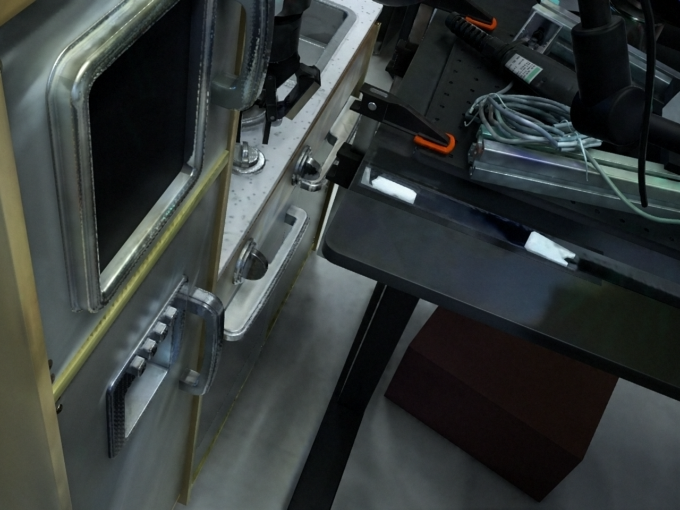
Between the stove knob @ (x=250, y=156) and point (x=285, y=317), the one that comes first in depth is the stove knob @ (x=250, y=156).
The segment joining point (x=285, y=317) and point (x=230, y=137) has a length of 86 centimetres.
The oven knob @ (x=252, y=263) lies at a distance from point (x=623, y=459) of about 92 centimetres.
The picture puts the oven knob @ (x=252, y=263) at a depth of 82 centimetres.
